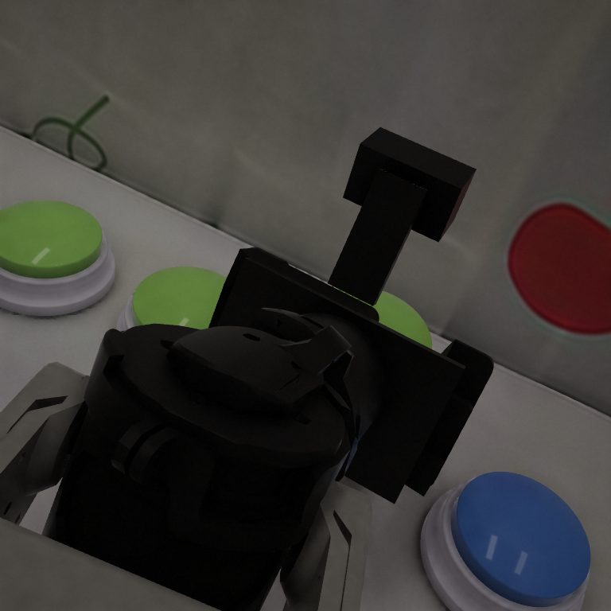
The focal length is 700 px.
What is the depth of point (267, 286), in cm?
29.8
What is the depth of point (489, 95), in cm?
40.3
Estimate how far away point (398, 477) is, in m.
0.291
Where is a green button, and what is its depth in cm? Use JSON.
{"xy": [44, 260], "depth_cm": 42.4}
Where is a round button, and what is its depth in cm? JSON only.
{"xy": [540, 546], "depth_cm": 34.0}
